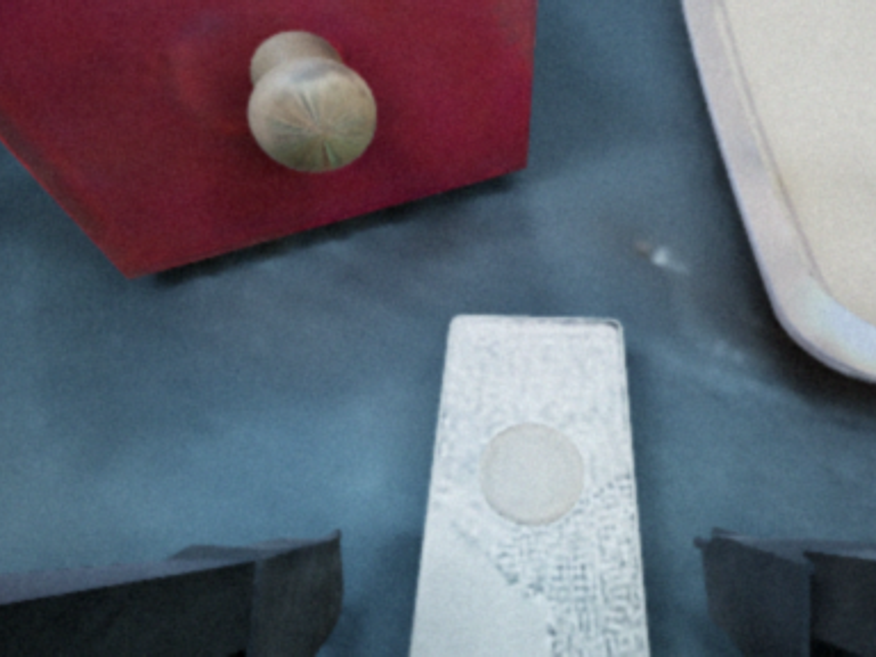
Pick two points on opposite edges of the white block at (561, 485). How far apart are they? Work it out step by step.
True size: about 3.6 cm
Edge pixels: (431, 485), (633, 485)
Apparent size = 633 - 431 = 202 px
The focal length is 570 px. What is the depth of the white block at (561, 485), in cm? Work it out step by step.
Depth = focal length * true size / apparent size = 570 * 3.6 / 202 = 10.2 cm
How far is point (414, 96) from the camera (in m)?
0.134
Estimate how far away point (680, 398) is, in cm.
13.6
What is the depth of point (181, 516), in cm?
11.8
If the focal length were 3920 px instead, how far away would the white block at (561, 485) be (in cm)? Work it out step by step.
Depth = focal length * true size / apparent size = 3920 * 3.6 / 202 = 69.9 cm
